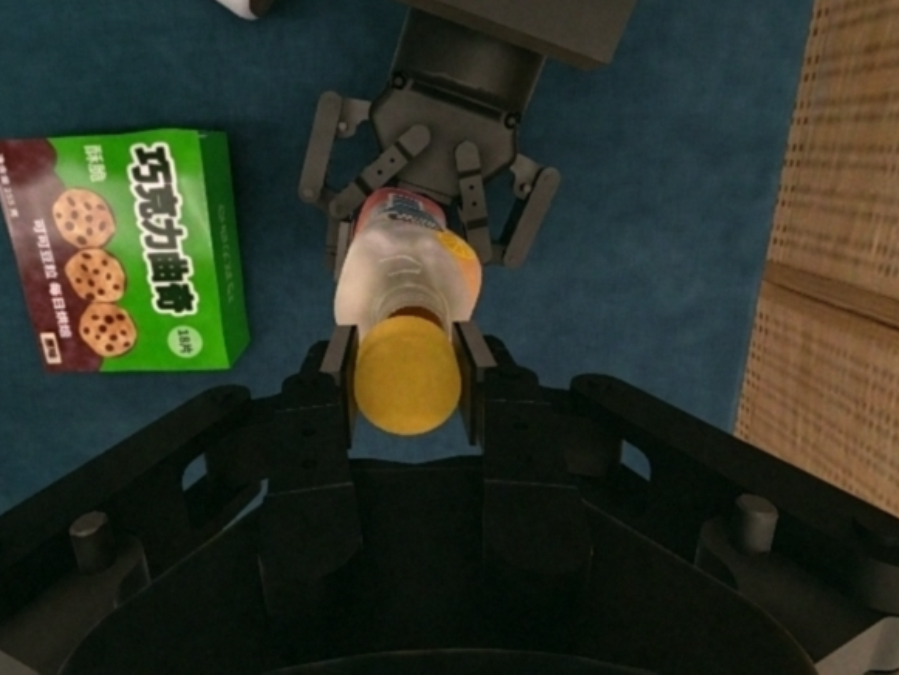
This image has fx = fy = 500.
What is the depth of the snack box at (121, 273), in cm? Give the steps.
Actual size ≈ 16.0 cm
Endpoints: (105, 134), (132, 369)
Apparent size = √((132 - 105)² + (369 - 134)²) = 237 px
Depth = focal length × actual size / apparent size = 500 × 16.0 / 237 = 33.8 cm
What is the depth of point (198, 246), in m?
0.332
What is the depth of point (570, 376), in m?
0.419
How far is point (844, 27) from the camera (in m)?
0.703
